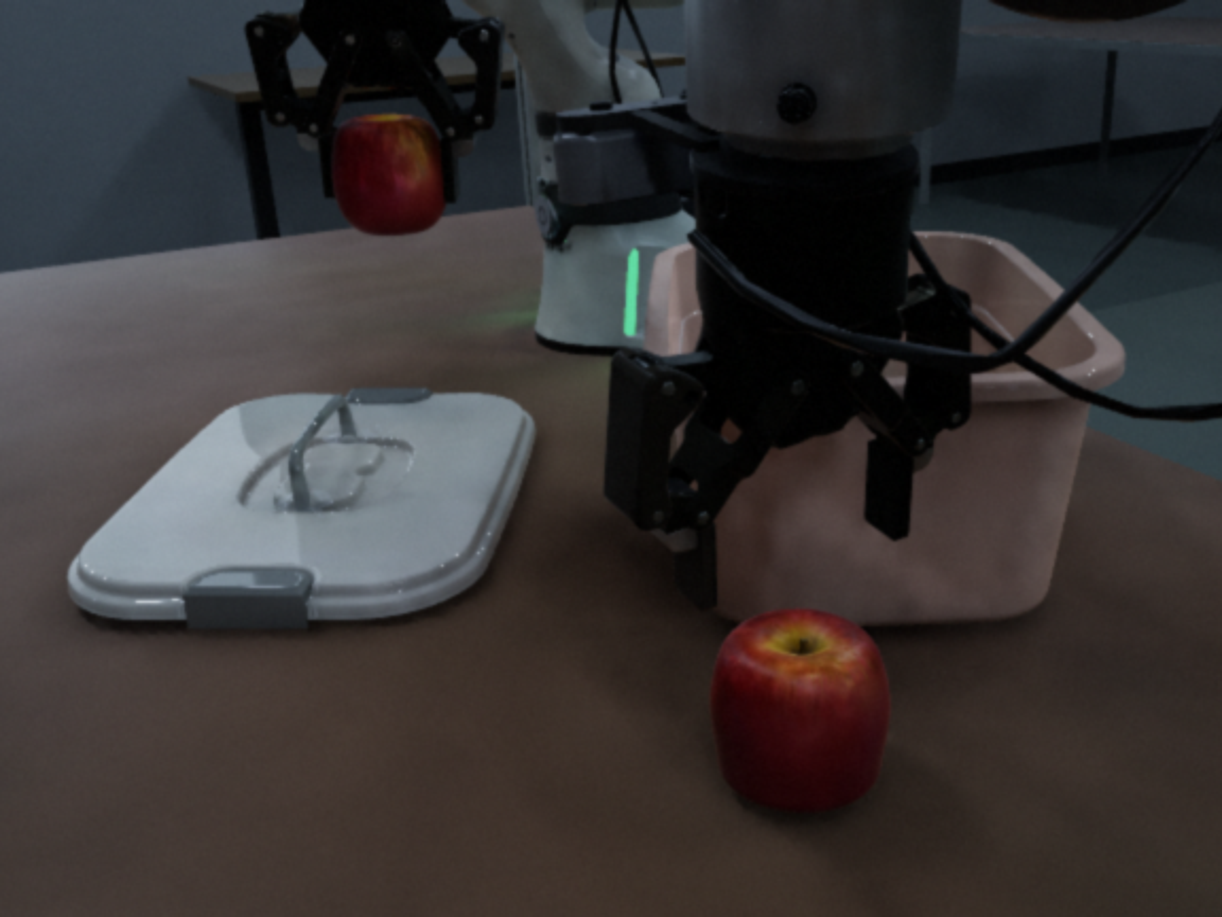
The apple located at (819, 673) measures seven centimetres across.
